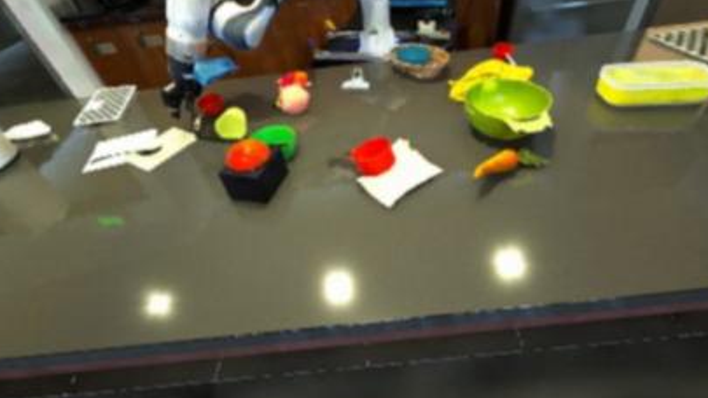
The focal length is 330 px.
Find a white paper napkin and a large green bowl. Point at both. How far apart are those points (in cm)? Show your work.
White paper napkin: pixel (380, 185), depth: about 68.3 cm
Large green bowl: pixel (511, 102), depth: about 84.1 cm
Gap in the image plane: about 40.3 cm
Depth gap = 84.1 - 68.3 = 15.8 cm
Straight-line distance = sqrt(gap in the image plane^2 + depth gap^2) = sqrt(40.3^2 + 15.8^2) = 43.3 cm
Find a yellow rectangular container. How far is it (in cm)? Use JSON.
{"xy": [659, 77], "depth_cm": 86.6}
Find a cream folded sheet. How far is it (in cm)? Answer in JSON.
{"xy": [184, 138], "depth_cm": 93.3}
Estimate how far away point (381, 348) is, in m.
1.300
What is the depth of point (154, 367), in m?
1.335
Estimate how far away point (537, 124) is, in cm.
67.2
